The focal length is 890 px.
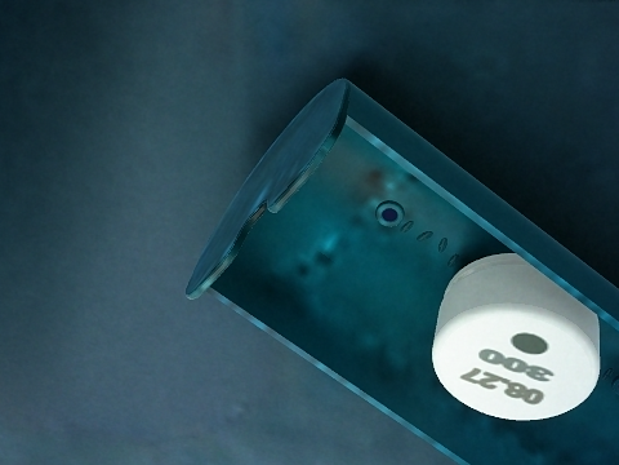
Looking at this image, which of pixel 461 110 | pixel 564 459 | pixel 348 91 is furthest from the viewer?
pixel 564 459

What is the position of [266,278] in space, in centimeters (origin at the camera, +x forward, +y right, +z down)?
(22.4, -1.1, 1.2)

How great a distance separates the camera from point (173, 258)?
0.260 m

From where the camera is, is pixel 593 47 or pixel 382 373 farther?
pixel 382 373

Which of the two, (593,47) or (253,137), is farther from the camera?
(253,137)

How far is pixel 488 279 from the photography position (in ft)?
0.703

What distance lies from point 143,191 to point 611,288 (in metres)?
0.125

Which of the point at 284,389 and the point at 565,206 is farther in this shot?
the point at 284,389

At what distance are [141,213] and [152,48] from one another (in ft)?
0.172

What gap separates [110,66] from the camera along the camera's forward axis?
0.741ft

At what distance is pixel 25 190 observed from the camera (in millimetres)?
256

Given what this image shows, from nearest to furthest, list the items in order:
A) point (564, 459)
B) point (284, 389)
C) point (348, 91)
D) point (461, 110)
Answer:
point (348, 91) → point (461, 110) → point (564, 459) → point (284, 389)

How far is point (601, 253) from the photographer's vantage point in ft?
0.758

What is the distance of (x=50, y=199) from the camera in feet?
0.839

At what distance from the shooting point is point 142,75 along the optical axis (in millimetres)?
226

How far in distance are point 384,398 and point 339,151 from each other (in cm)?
6.3

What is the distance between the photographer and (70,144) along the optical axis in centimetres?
24.3

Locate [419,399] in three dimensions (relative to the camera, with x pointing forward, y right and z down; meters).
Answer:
(0.233, 0.029, 0.043)

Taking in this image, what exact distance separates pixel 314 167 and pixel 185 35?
6.4 cm

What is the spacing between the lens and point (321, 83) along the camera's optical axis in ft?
0.713

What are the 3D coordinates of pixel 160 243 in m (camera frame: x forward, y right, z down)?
(0.258, -0.043, 0.003)

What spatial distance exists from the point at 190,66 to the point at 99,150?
3.9 cm

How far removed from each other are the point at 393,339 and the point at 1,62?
12.6 centimetres
